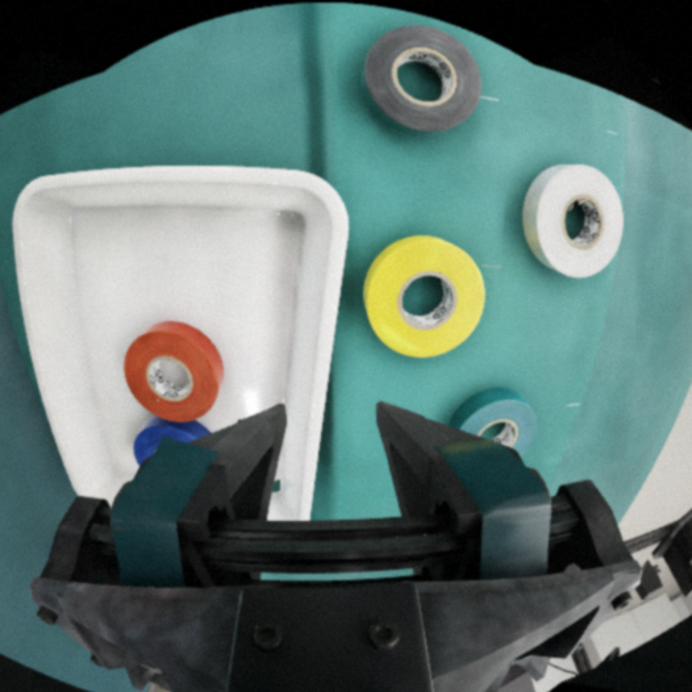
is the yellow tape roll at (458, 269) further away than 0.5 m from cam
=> Nope
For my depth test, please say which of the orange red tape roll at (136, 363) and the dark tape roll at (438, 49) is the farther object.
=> The orange red tape roll
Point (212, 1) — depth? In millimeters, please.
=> 11 mm
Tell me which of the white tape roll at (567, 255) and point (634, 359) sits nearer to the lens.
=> The white tape roll at (567, 255)
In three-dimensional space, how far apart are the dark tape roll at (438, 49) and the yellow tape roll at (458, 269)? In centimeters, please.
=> 13.3 cm
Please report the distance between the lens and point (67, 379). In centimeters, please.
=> 24.2 cm
